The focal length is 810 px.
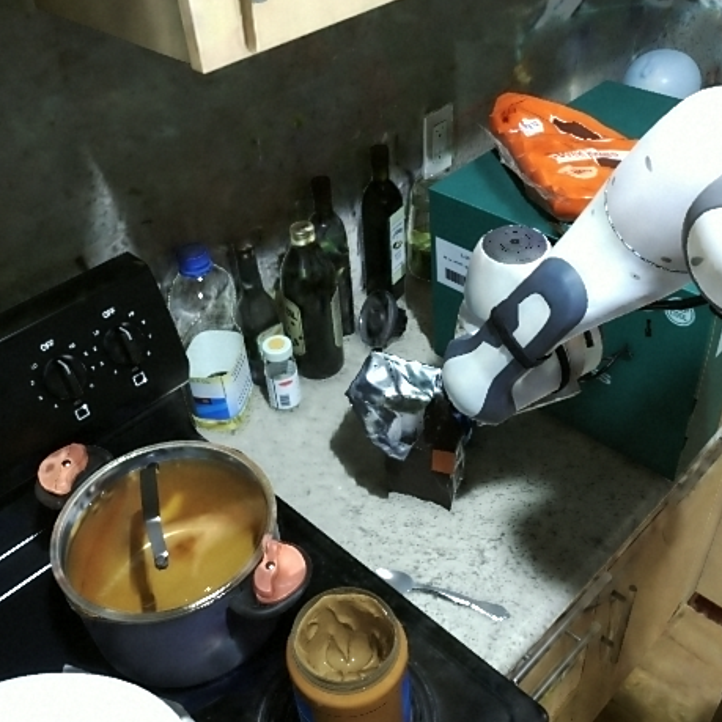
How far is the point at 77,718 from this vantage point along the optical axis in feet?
1.79

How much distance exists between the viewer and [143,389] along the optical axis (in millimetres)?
967

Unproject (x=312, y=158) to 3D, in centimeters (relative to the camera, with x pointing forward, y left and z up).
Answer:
(120.8, 7.2, 29.9)

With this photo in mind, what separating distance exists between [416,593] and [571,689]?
20.43 inches

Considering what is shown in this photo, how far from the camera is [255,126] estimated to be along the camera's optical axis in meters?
1.11

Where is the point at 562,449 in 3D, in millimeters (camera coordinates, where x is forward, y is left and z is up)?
(1115, -276, -121)

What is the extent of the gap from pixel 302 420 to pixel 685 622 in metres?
1.18

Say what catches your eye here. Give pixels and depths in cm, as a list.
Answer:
- clear plastic bottle (211, 320): 105.8 cm
- silver spoon (394, 579): 97.0 cm
- pot (192, 640): 76.6 cm

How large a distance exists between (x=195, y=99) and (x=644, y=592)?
106.3 centimetres

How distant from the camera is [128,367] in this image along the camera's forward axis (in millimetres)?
945

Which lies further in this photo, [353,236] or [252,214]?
[353,236]

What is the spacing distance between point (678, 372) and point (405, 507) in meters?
0.38

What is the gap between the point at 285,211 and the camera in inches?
47.83

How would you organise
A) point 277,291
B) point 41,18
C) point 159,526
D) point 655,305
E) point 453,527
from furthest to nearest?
point 277,291
point 453,527
point 41,18
point 159,526
point 655,305

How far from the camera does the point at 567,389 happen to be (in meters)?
0.97

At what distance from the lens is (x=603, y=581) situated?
1032mm

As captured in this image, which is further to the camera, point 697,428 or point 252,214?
point 252,214

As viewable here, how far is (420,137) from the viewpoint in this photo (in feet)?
4.48
